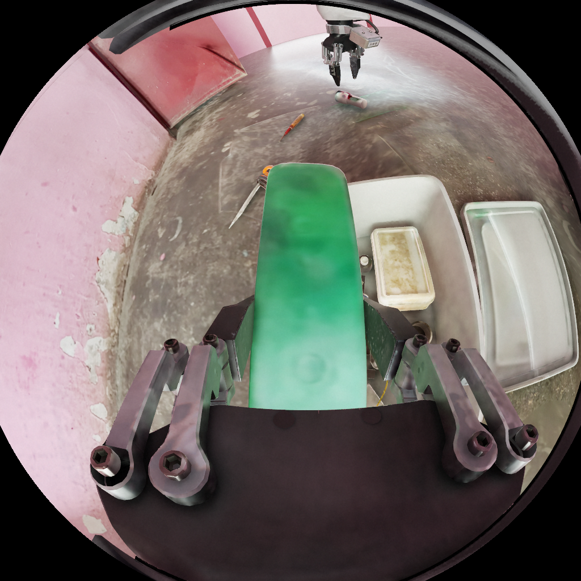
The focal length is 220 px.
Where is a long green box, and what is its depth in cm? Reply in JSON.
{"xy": [311, 349], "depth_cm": 10.5}
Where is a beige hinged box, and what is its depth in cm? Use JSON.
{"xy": [401, 291], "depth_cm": 20.0}
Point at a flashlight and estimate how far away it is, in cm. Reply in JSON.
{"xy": [349, 98], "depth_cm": 36.5}
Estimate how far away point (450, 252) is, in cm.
16.8
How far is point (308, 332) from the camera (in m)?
0.107
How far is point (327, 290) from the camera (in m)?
0.114
